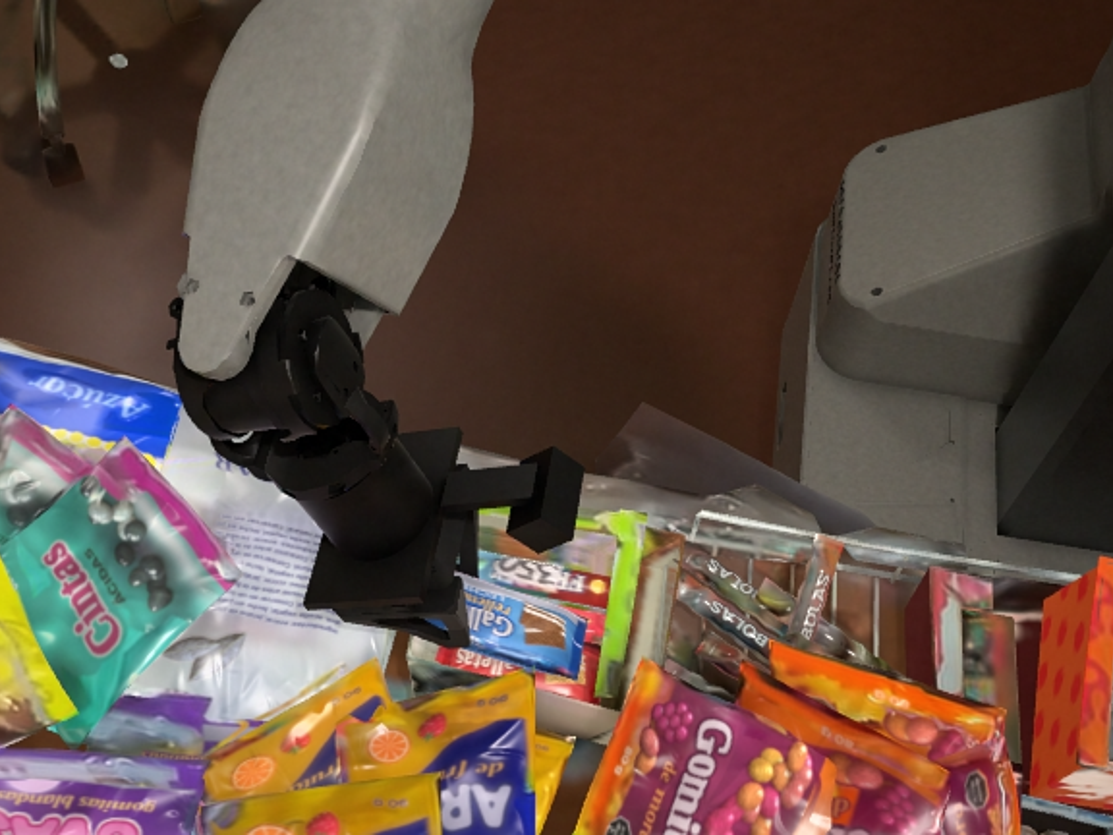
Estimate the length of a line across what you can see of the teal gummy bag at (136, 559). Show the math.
True size ≈ 10.6 cm
Edges: (39, 647), (193, 509)
Apparent size = √((193 − 39)² + (647 − 509)²) = 207 px
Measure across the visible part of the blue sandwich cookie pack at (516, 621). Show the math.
True size ≈ 3.8 cm
Edges: (504, 660), (525, 595)
Apparent size = √((525 − 504)² + (660 − 595)²) = 68 px
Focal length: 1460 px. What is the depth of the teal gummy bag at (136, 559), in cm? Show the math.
Distance from the camera = focal length × true size ÷ apparent size = 1460 × 10.6 ÷ 207 = 74.8 cm
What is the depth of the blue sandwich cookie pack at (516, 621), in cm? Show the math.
Distance from the camera = focal length × true size ÷ apparent size = 1460 × 3.8 ÷ 68 = 81.6 cm
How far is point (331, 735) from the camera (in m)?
0.743
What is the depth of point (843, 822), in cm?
68.1
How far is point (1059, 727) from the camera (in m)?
0.755
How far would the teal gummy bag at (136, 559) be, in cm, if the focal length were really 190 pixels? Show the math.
Distance from the camera = focal length × true size ÷ apparent size = 190 × 10.6 ÷ 207 = 9.7 cm
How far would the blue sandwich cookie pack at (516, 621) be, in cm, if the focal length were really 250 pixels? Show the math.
Distance from the camera = focal length × true size ÷ apparent size = 250 × 3.8 ÷ 68 = 14.0 cm
